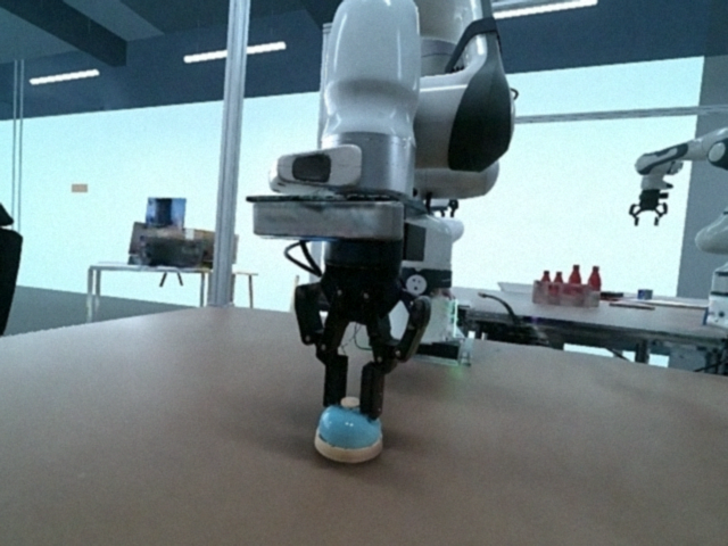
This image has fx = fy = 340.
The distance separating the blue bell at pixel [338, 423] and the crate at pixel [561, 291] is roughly 176.0 cm.
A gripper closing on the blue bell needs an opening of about 6.2 cm.
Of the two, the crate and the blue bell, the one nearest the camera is the blue bell.
